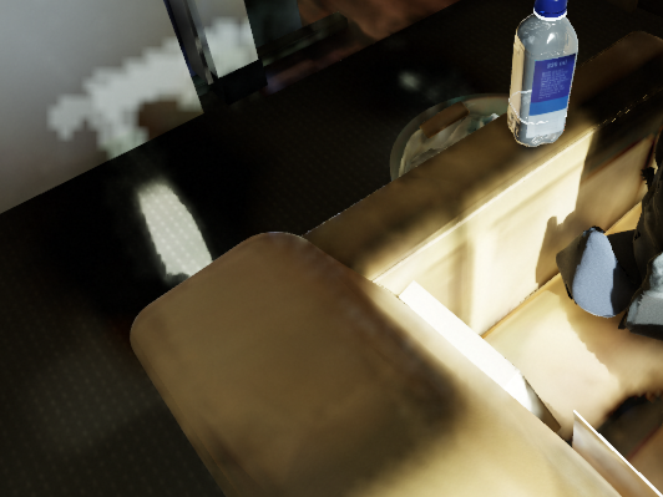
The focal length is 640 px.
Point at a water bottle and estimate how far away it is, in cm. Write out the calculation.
Location: (547, 51)
Edges: (511, 74), (571, 84)
Span in the image = √((571 - 511)² + (84 - 74)²) = 61 px
True span ≈ 6.7 cm
Distance = focal length · true span / span in the image = 640 · 6.7 / 61 = 70.3 cm
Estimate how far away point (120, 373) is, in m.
1.384
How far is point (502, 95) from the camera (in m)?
1.383
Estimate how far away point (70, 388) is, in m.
1.367
